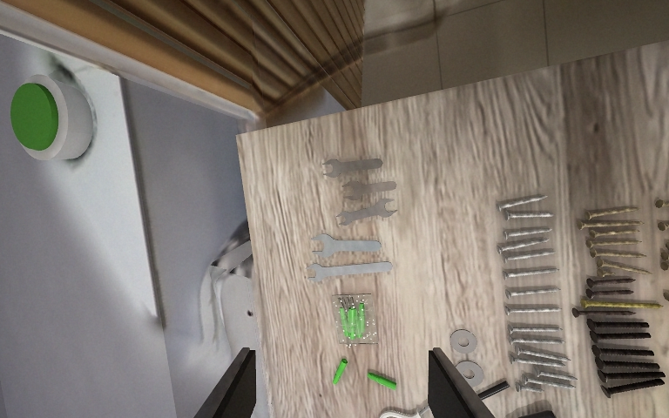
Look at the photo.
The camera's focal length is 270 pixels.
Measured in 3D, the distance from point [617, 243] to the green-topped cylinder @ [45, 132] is 46 cm.
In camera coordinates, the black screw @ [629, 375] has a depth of 21 cm.
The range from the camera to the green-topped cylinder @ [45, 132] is 23 cm.
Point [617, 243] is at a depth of 20 cm.
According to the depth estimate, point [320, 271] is 28 cm from the camera.
